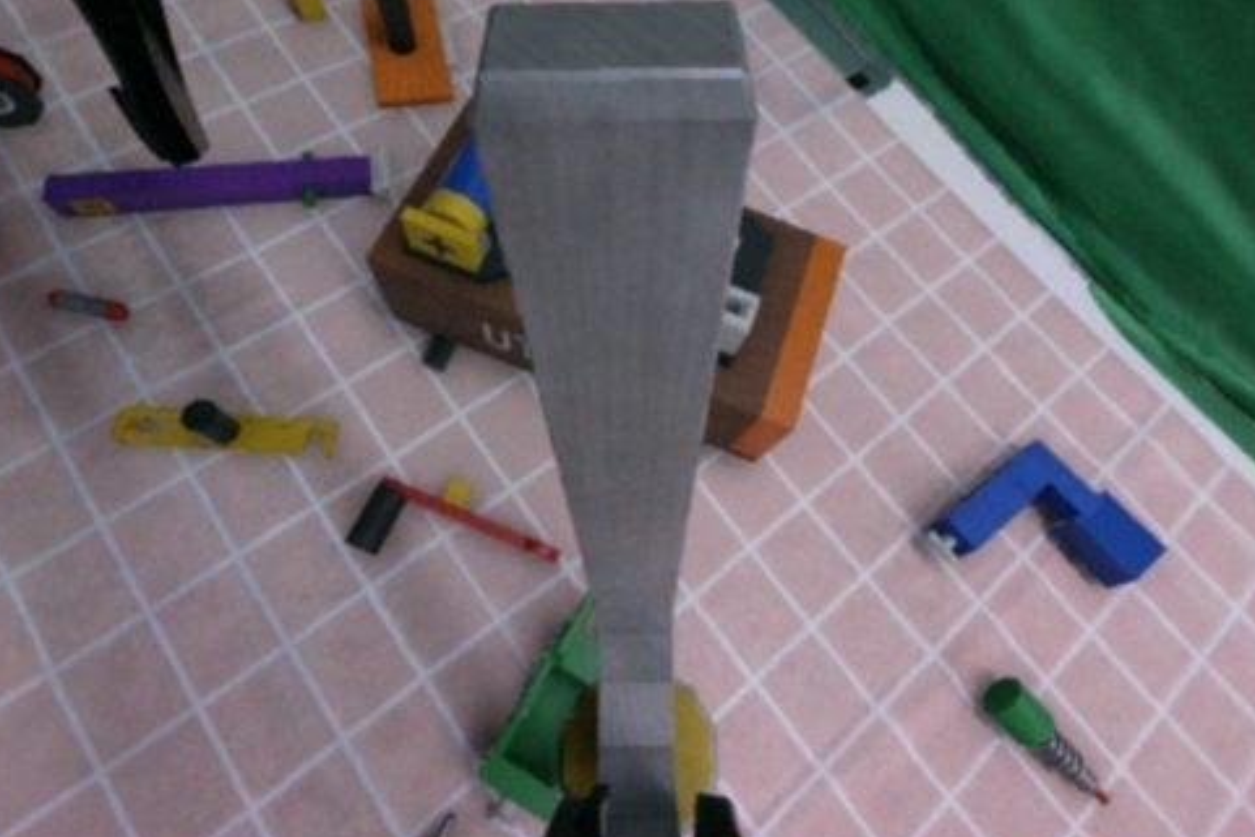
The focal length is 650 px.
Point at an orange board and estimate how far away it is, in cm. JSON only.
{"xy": [410, 71], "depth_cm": 40.6}
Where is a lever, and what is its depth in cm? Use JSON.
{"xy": [382, 504], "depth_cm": 30.1}
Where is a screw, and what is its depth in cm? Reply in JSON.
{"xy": [1000, 702], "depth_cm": 30.6}
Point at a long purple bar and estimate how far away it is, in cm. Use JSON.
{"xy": [95, 186], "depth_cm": 34.0}
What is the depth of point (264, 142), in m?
0.38
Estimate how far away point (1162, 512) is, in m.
0.37
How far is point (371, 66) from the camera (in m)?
0.41
